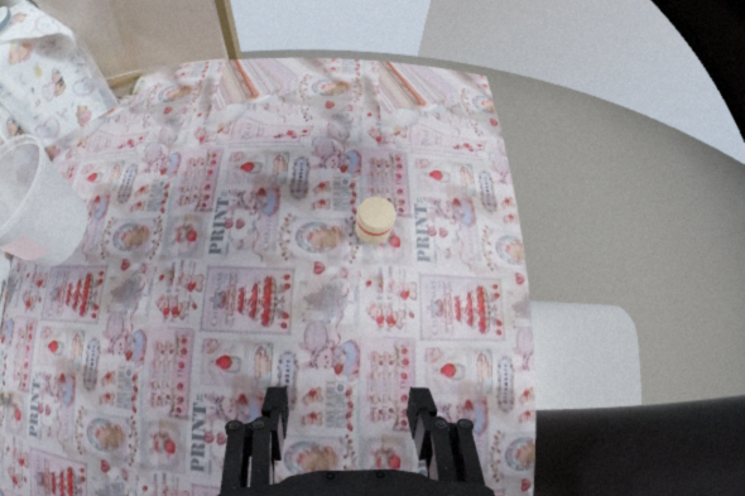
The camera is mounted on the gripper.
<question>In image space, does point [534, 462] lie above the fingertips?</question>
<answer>no</answer>
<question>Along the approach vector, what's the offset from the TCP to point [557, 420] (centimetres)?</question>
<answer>11.2 cm</answer>
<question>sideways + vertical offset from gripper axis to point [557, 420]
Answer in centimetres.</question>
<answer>right 22.5 cm and down 14.2 cm</answer>
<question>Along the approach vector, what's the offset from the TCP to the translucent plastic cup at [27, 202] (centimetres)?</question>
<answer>9.8 cm</answer>
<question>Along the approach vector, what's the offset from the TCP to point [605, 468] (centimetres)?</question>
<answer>0.5 cm</answer>
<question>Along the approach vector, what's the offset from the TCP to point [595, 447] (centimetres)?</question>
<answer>3.2 cm</answer>
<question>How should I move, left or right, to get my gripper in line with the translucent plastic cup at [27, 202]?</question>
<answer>left</answer>
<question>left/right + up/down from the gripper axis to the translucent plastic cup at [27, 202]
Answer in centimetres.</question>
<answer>left 24.5 cm and up 9.2 cm</answer>
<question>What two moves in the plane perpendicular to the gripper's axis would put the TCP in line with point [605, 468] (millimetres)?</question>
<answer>right 199 mm and down 96 mm</answer>
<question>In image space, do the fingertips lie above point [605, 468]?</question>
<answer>yes</answer>
